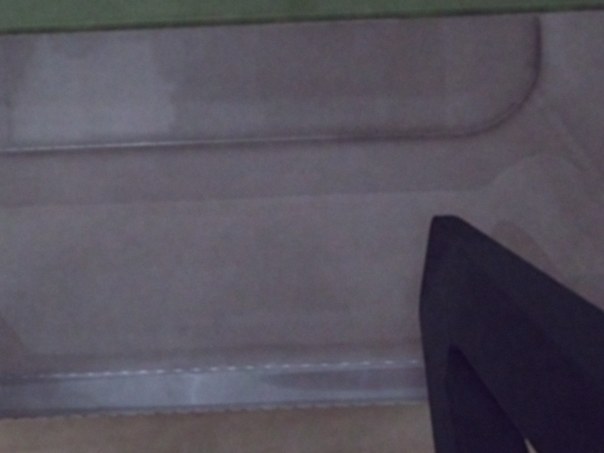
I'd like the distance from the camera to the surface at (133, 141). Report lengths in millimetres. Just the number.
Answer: 173
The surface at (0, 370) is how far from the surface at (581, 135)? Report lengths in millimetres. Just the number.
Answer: 99
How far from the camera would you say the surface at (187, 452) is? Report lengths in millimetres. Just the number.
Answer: 189
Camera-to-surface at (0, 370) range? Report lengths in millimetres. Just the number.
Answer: 122
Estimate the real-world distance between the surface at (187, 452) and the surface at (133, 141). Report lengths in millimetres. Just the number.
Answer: 64
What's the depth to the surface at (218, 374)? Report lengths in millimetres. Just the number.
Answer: 123
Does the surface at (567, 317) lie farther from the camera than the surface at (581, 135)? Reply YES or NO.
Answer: NO.
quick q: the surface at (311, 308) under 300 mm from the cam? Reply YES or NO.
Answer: YES.
